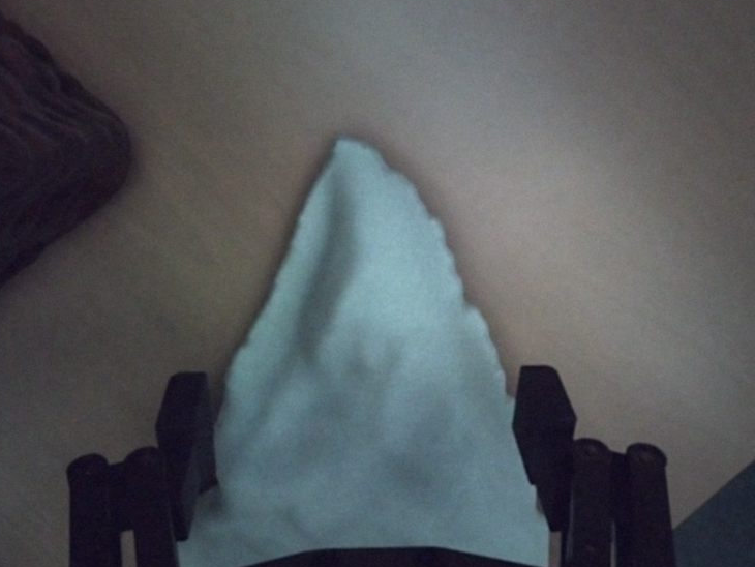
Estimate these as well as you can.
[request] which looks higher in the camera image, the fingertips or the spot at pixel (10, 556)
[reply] the fingertips
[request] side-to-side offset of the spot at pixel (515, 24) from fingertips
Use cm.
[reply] right: 4.2 cm
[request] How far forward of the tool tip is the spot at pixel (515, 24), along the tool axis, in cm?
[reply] 7.2 cm
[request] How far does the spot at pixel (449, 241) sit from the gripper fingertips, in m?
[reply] 0.060 m
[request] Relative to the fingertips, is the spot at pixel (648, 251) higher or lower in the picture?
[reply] higher
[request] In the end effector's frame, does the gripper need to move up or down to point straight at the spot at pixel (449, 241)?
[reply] up
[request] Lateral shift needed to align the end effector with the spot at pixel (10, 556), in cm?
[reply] left: 10.3 cm
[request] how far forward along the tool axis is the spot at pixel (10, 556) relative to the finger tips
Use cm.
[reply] 2.0 cm
